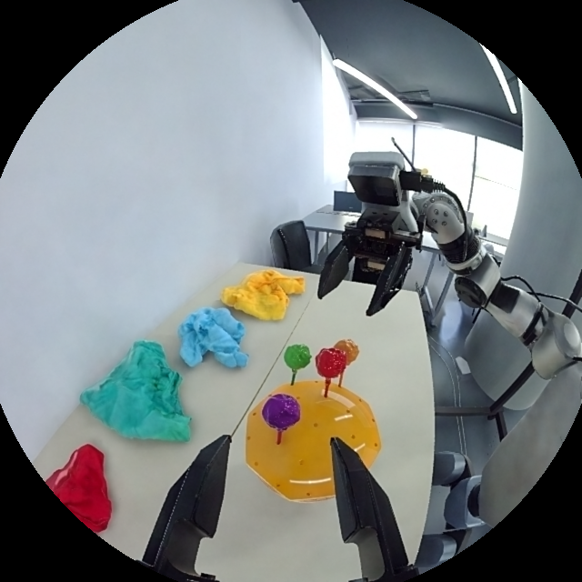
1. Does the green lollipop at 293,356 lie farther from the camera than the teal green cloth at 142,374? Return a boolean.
false
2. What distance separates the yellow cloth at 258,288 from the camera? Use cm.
68.4 cm.
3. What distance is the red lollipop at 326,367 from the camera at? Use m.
Depth: 0.165 m.
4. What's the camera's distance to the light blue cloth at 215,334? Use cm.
51.5 cm.
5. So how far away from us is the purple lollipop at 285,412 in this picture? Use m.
Close to 0.125 m.
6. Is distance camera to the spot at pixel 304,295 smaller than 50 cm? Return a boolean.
false
